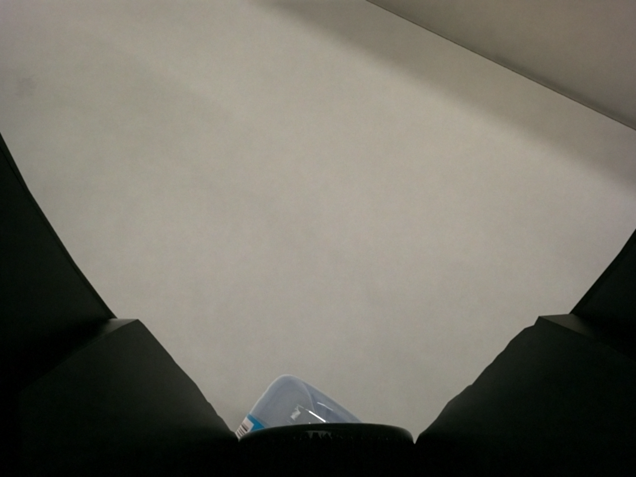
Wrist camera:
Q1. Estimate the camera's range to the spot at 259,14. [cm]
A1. 40.8 centimetres

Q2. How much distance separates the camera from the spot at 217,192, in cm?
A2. 31.3 centimetres

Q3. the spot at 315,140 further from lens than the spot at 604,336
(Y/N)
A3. Y

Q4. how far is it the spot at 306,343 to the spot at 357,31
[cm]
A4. 28.3 centimetres

